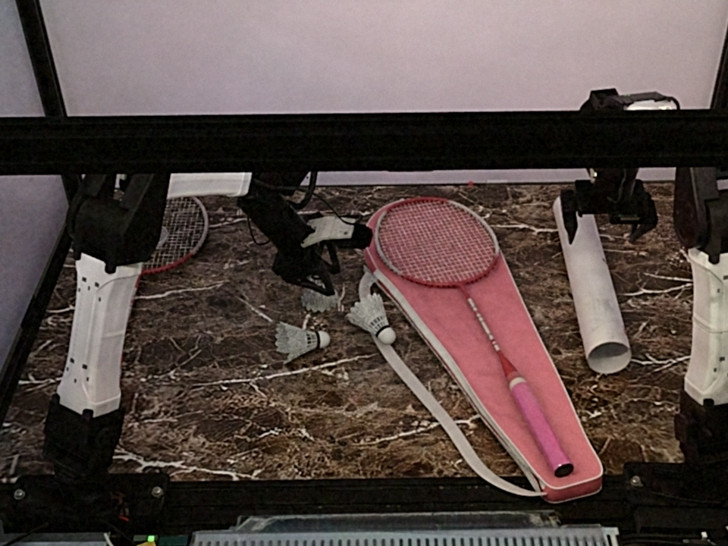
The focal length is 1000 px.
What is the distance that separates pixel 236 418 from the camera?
144.1 cm

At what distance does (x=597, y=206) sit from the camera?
1451 mm

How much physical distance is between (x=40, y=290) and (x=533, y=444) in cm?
90.3

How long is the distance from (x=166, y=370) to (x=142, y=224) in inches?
16.50

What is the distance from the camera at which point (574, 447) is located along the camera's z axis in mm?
1341

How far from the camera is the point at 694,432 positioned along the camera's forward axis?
3.991ft

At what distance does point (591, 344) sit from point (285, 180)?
507 millimetres

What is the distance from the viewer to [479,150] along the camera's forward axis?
2.237 ft

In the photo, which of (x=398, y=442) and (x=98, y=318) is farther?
(x=398, y=442)

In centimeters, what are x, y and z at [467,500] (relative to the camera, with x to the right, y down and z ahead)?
(13.6, 29.9, 131.5)

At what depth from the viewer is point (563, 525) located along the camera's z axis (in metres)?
1.280

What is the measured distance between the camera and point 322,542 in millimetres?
1266

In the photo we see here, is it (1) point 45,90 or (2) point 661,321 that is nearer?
(2) point 661,321

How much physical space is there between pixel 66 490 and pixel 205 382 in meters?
0.298

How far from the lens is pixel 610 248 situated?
1.733 meters

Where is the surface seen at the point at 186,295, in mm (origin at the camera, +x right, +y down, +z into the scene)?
(-293, 37, 1661)

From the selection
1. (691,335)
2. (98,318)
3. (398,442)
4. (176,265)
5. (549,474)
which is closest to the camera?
(98,318)
